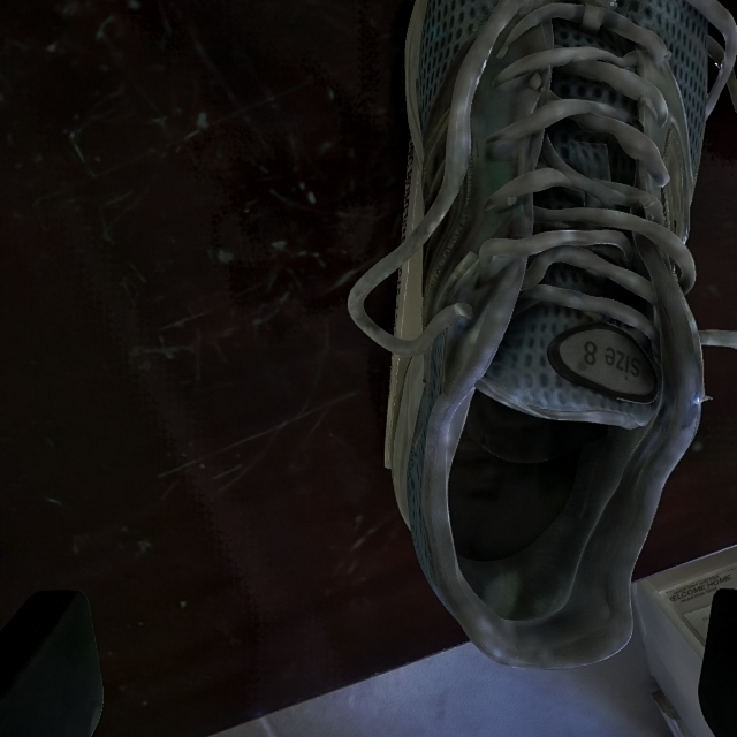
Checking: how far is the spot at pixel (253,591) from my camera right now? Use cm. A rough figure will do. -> About 28 cm.
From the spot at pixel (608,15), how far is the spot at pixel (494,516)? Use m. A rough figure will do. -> About 0.17 m.
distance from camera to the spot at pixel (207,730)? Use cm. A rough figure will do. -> About 30 cm.
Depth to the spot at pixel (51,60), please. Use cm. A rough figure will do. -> About 21 cm.
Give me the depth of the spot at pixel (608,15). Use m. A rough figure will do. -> About 0.16 m.
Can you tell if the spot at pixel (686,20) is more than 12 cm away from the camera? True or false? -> True.
